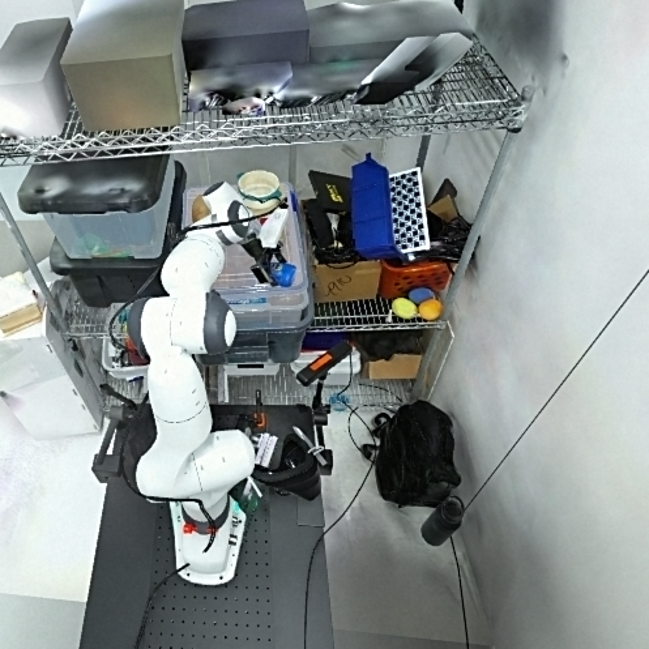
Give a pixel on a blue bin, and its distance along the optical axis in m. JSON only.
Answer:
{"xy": [372, 230], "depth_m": 1.762}

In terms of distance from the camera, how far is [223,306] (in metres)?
1.006

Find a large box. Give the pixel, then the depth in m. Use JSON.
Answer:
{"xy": [132, 35], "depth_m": 1.082}

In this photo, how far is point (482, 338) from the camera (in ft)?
6.185

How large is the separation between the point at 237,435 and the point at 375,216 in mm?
902

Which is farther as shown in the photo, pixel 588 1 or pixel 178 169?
pixel 178 169

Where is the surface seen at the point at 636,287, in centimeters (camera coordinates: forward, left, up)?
(118.2, -54.9, 8.8)

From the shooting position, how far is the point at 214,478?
3.723ft

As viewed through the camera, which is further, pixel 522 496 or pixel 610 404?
pixel 522 496

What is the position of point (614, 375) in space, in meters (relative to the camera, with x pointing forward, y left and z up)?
(1.291, -0.545, -0.080)

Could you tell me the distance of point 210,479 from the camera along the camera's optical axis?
3.715 ft

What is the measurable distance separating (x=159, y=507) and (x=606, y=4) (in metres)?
1.541

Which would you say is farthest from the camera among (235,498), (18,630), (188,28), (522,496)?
(18,630)

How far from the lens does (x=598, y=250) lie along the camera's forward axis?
126.8cm

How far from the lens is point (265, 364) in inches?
89.43

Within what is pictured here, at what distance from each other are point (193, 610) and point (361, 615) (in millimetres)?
884

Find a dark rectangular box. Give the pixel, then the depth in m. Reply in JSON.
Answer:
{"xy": [251, 22], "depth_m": 1.271}

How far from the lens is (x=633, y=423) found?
1260 mm

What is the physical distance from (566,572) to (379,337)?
37.38 inches

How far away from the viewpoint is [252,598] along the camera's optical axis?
1.409 metres
